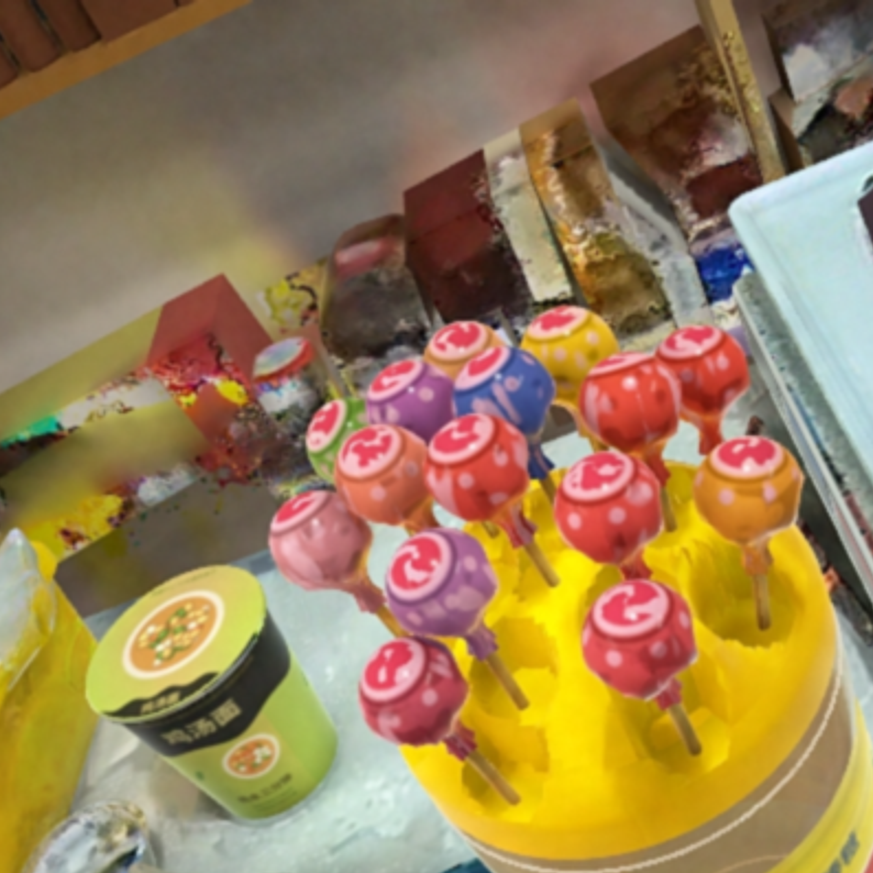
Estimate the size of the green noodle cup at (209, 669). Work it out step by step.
Physical size ≈ 14.3 cm
Edge pixels: (128, 609), (332, 760)
Apparent size = √((332 − 128)² + (760 − 609)²) = 254 px
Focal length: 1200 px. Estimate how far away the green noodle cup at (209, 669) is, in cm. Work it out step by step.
Distance = focal length × physical size / apparent size = 1200 × 14.3 / 254 = 67.6 cm
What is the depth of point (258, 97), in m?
1.485
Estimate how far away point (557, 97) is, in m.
1.518
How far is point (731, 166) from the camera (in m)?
1.403
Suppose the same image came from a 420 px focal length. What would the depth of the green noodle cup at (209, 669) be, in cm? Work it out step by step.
Distance = focal length × physical size / apparent size = 420 × 14.3 / 254 = 23.6 cm
